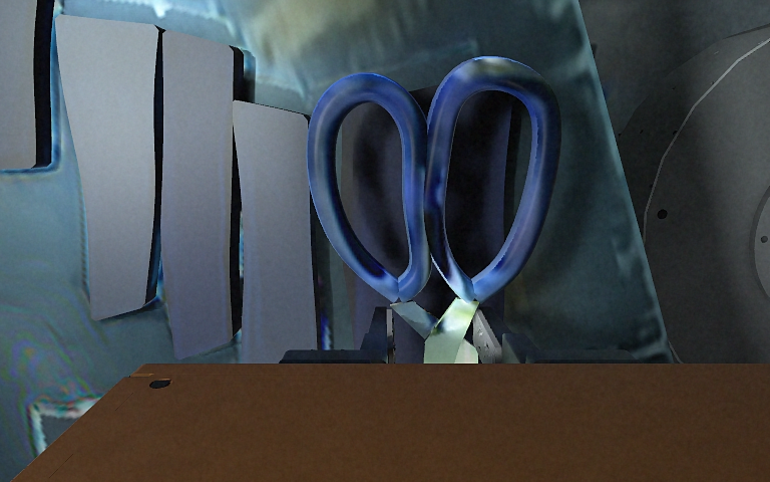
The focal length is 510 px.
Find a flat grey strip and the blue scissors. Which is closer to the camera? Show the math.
Flat grey strip: pixel (206, 298), depth ≈ 22.3 cm
Blue scissors: pixel (456, 85), depth ≈ 17.4 cm
Compare the depths: 17.4 < 22.3
Answer: blue scissors
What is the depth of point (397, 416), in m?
0.097
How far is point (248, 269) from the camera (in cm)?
22.0
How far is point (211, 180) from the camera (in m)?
0.212
